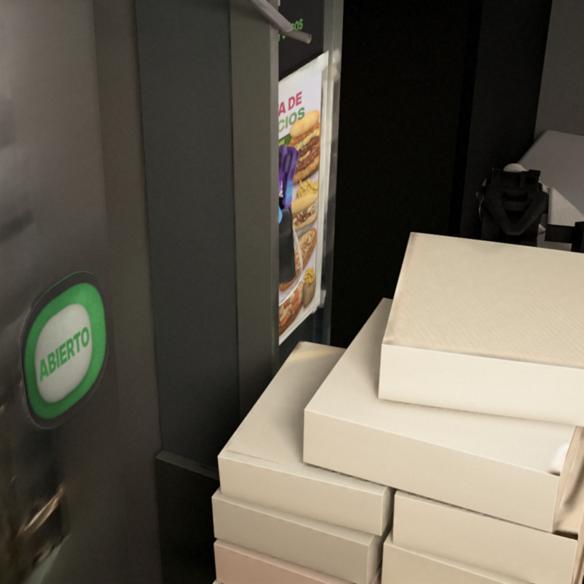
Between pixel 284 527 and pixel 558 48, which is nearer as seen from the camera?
pixel 284 527

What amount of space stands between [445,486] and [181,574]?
0.689 m

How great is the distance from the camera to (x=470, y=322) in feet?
3.311

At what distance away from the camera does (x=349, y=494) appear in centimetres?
100.4

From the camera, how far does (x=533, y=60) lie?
2840 mm

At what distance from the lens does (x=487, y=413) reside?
98.6 cm

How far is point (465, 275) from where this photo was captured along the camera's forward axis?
3.580ft

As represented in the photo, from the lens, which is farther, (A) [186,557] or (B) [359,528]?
(A) [186,557]

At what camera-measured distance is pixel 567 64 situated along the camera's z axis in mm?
2927

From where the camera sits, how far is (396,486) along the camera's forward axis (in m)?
0.988

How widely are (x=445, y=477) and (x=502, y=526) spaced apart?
0.068 metres

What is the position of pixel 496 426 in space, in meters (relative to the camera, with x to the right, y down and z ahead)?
(0.188, 0.124, 0.972)

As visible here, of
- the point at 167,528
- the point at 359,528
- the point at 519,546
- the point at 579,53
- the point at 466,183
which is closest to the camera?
the point at 519,546

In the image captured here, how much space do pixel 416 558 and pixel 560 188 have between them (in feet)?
5.929

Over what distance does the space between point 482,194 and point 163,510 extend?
0.626m

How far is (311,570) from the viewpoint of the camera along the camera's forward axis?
107.0cm

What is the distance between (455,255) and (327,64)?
625 millimetres

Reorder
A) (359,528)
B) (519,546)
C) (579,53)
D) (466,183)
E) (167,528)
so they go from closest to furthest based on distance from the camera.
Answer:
(519,546), (359,528), (167,528), (466,183), (579,53)

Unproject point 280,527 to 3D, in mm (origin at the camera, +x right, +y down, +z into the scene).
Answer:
(-12, 236, 1055)

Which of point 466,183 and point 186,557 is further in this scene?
point 466,183

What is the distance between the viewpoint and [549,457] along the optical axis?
933 mm

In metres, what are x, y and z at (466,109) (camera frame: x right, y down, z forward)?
(0.402, -0.421, 2.435)

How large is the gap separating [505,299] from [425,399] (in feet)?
0.461
